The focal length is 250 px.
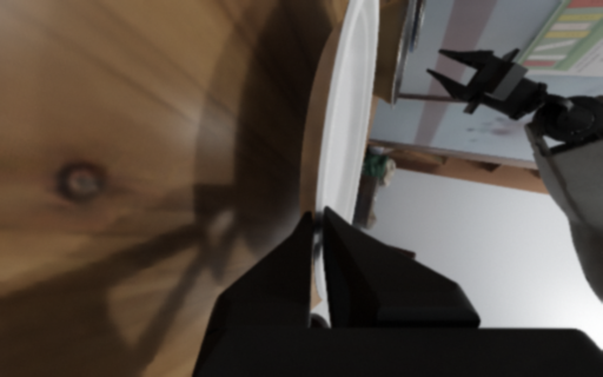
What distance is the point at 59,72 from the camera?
0.211 feet

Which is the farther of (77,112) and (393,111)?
(393,111)

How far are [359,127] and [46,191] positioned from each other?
273mm

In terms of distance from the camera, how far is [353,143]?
11.66 inches

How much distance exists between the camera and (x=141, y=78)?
83 mm

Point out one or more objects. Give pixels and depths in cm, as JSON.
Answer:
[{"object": "small metal bowl", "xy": [412, 50], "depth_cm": 43.3}]

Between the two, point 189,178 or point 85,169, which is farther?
point 189,178

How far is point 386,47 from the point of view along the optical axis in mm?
310

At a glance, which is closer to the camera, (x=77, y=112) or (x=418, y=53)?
(x=77, y=112)

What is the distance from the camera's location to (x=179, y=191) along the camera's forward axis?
0.354 feet

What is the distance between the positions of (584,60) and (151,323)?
1426 mm

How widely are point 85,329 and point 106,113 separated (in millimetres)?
72

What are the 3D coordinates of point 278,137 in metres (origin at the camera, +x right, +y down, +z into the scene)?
(-0.016, -0.036, 0.178)

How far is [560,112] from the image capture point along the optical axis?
0.367 meters

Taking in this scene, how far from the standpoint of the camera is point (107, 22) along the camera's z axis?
0.071 metres

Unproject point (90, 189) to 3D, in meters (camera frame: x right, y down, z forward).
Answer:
(-0.065, 0.000, 0.076)

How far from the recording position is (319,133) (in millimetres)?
116

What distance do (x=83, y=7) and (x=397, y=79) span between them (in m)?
0.444
